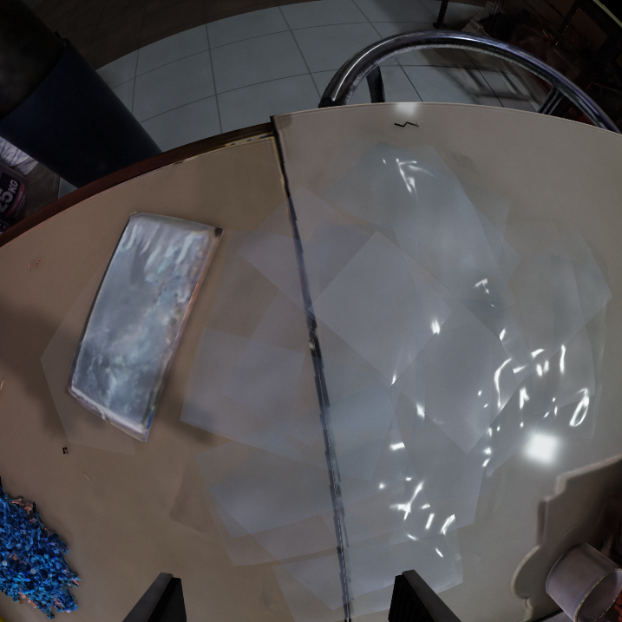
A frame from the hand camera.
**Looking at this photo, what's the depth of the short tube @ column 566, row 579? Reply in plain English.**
It's about 15.1cm away.

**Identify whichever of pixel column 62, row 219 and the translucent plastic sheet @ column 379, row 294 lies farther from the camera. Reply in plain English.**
Pixel column 62, row 219 is further.

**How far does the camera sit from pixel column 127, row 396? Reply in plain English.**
Roughly 21.1cm from the viewpoint.

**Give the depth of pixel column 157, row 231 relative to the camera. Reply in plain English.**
I'd say 23.3cm.

